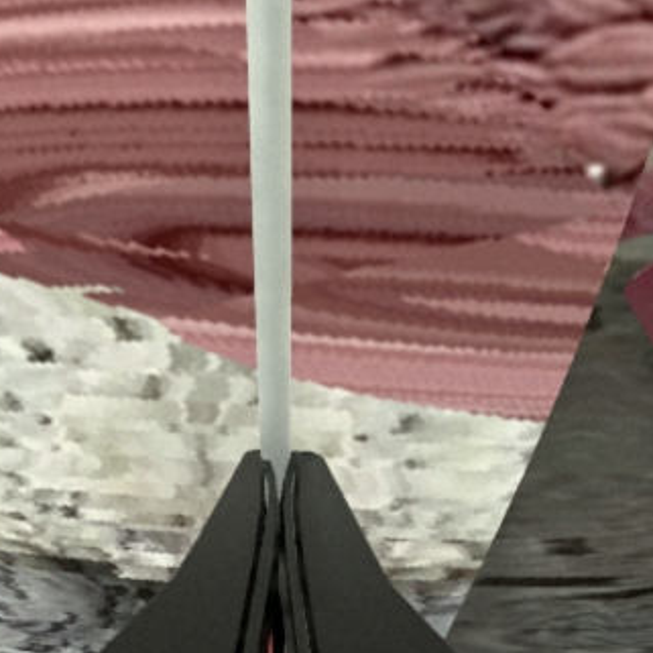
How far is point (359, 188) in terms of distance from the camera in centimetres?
10.4

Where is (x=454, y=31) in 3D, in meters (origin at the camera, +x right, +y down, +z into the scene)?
(0.016, -0.035, 0.090)

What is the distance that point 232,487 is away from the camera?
0.090 m

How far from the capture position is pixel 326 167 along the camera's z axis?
0.336ft

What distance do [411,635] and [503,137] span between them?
0.064 m

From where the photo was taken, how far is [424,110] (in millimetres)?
97

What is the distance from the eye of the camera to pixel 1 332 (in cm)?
12.1

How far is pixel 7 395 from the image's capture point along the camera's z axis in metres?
0.130

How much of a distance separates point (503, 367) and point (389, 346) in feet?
0.061

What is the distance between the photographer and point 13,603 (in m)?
0.176

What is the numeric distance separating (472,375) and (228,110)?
5.7 centimetres

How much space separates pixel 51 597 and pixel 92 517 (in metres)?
0.038

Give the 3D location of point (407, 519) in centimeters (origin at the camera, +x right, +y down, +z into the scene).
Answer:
(1.6, 3.7, 14.8)

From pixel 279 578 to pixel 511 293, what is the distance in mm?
55

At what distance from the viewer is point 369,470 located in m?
0.139

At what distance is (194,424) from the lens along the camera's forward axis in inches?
5.24

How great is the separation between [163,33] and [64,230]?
3.4 cm

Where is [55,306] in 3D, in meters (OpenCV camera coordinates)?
(-0.042, -0.003, 0.118)
